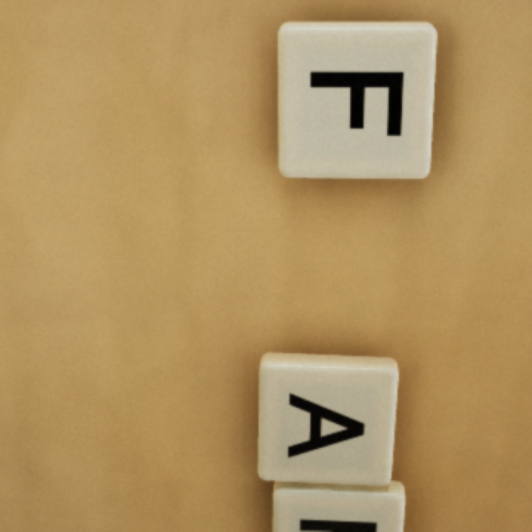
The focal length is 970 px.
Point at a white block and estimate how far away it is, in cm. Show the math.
Location: (325, 118)
Edges: (357, 22), (357, 178)
Apparent size = 178 - 22 = 156 px
Actual size ≈ 1.9 cm
Depth = focal length * actual size / apparent size = 970 * 1.9 / 156 = 11.8 cm
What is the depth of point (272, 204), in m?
0.127
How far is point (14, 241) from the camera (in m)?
0.130
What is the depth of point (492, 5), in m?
0.116
